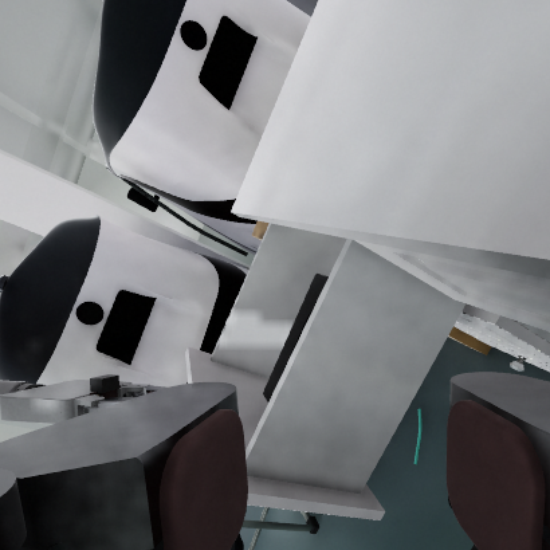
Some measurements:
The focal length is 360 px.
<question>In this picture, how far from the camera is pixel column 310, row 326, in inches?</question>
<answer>It's about 13.9 inches away.</answer>
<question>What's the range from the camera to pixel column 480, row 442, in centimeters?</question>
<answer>The depth is 6.0 centimeters.</answer>
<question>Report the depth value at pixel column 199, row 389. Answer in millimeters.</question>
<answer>I'd estimate 90 millimeters.</answer>
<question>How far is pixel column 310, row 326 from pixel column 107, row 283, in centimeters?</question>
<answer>Best guess: 72.2 centimeters.</answer>
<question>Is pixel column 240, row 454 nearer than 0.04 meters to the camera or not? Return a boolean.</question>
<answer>False</answer>
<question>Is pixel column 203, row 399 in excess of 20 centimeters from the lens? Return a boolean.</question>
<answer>False</answer>
